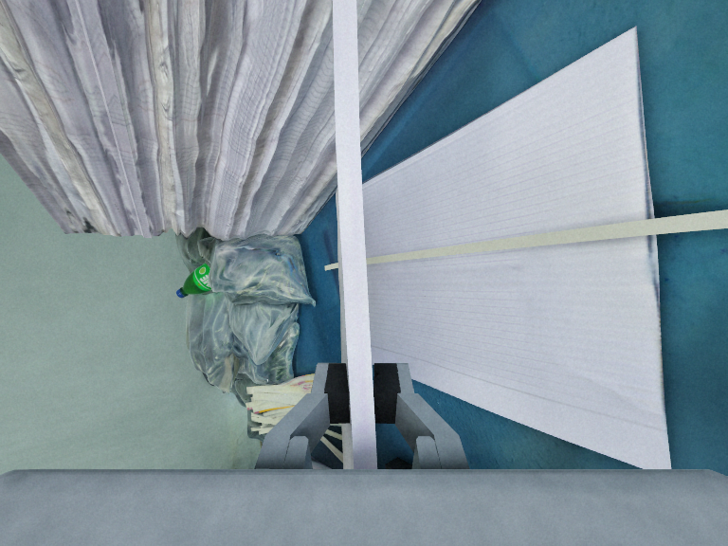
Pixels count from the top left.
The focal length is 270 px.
From the viewpoint of this photo, the cream strip at pixel (622, 231) is 0.180 m away.
Relative to the camera, the cream strips at pixel (257, 390) sits at a depth of 0.809 m.
Between the spot at (404, 423) and the spot at (482, 207), the nearer to the camera turns out to be the spot at (404, 423).
The estimated distance from the cream strip at pixel (622, 231) to the cream strips at pixel (257, 390) is 0.889 m.
Between the spot at (462, 138) and the spot at (106, 173), the one that lies farther from the camera is the spot at (106, 173).
The distance from the camera to the spot at (619, 225) is 0.182 m.
